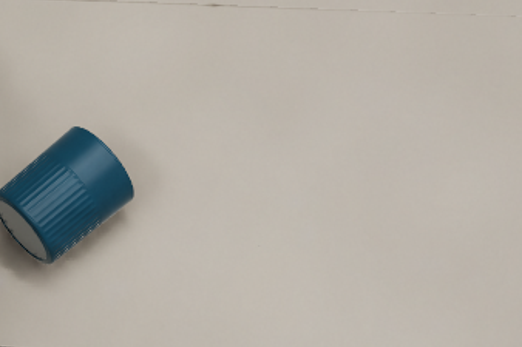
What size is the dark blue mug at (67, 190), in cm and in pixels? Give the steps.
Actual size ~ 11.6 cm
Edge pixels: (11, 235), (114, 154)
Size in the image = sqrt((114 - 11)**2 + (235 - 154)**2) = 131 px
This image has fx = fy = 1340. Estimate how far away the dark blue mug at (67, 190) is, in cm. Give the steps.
Distance = focal length * actual size / size in the image = 1340 * 11.6 / 131 = 118.7 cm
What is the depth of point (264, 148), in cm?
119.5
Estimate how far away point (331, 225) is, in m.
1.137
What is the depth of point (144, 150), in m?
1.209
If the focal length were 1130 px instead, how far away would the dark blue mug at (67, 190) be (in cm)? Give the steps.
Distance = focal length * actual size / size in the image = 1130 * 11.6 / 131 = 100.1 cm
